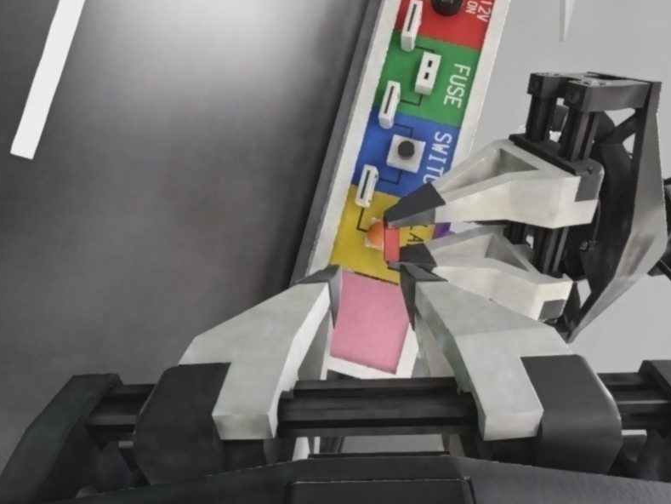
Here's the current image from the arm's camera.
far object the red fuse at (392,237) vs the link at (412,27): link
pixel (228,14) observed depth (cm): 26
nearest to cam (the fuse panel at (449,65)|pixel (141,147)): pixel (141,147)
deeper object, pixel (74,409) vs pixel (627,240): pixel (627,240)
pixel (201,197) distance from lens (cm): 28
